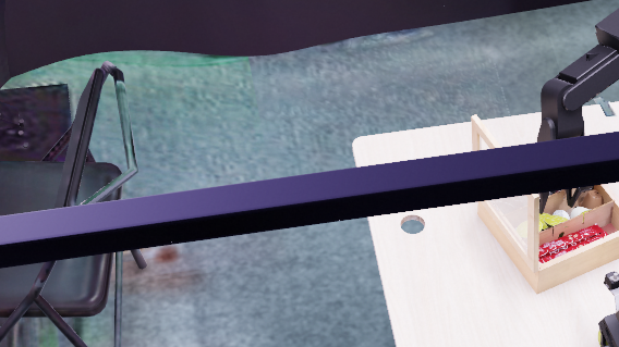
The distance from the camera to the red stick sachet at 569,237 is 3.99m.
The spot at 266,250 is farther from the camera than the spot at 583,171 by 2.72m.
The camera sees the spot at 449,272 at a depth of 4.00m.
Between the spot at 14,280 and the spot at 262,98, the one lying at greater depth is the spot at 262,98.
